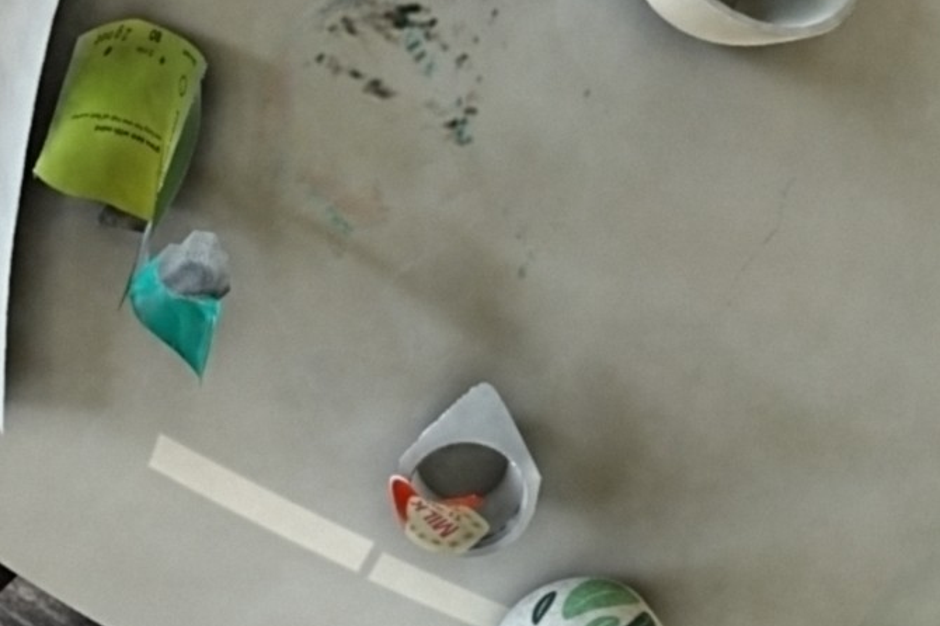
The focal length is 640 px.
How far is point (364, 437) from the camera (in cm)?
19.3
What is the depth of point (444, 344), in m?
0.186
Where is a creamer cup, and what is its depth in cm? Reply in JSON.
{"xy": [483, 491], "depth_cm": 19.7}
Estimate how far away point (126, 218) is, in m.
0.159
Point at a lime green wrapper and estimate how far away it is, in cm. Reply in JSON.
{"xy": [122, 68], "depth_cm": 15.0}
